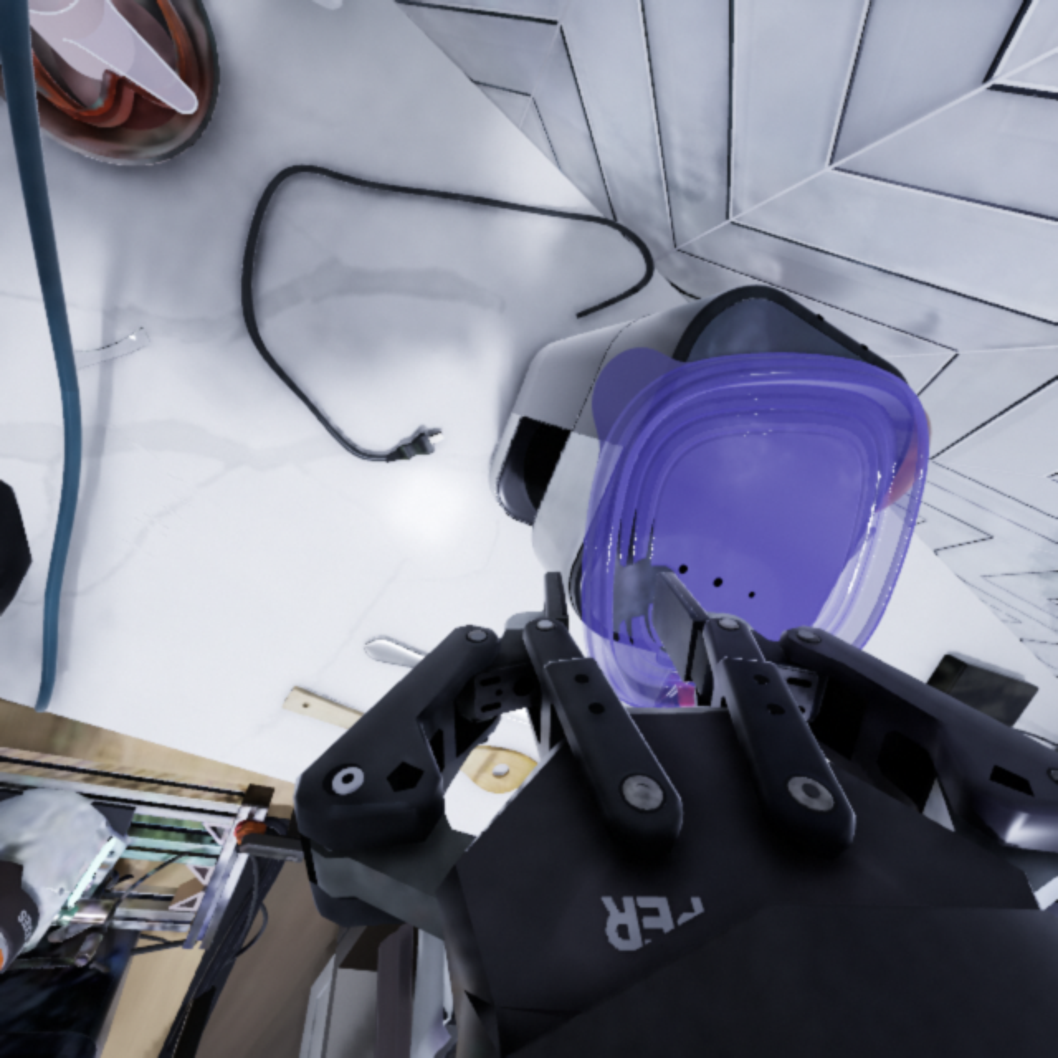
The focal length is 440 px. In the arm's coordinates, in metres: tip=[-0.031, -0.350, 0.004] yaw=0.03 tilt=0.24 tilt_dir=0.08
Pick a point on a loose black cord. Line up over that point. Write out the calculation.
Loose black cord: at (419, 445)
Going straight down, the gripper lands at: (584, 569)
Gap right in the image ~ -0.065 m
Gap up in the image ~ 0.025 m
Image right, in the arm's axes = (cos(yaw), sin(yaw)) = (cos(0.03), sin(0.03)) = (1.000, 0.030)
Image up, in the arm's axes = (-sin(yaw), cos(yaw)) = (-0.030, 1.000)
Move = gap right * image right + gap up * image up = -0.065 * (1.000, 0.030) + 0.025 * (-0.030, 1.000) = (-0.066, 0.023) m
New position = tip + move = (-0.031, -0.350) + (-0.066, 0.023) = (-0.097, -0.327) m
Length of the move = sqrt((-0.066)**2 + 0.023**2) = 0.070 m
Lined up before moving (within 0.02 m)? 0.070 >= 0.02, so no
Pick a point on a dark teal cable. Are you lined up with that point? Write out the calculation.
Dark teal cable: at (20, 88)
Going straight down, the gripper lands at: (584, 569)
Gap right in the image ~ -0.206 m
Gap up in the image ~ 0.183 m
Image right, in the arm's axes = (cos(yaw), sin(yaw)) = (cos(0.03), sin(0.03)) = (1.000, 0.030)
Image up, in the arm's axes = (-sin(yaw), cos(yaw)) = (-0.030, 1.000)
Move = gap right * image right + gap up * image up = -0.206 * (1.000, 0.030) + 0.183 * (-0.030, 1.000) = (-0.211, 0.177) m
New position = tip + move = (-0.031, -0.350) + (-0.211, 0.177) = (-0.242, -0.173) m
Length of the move = sqrt((-0.211)**2 + 0.177**2) = 0.275 m
Lined up (within 0.02 m)? 0.275 >= 0.02, so no
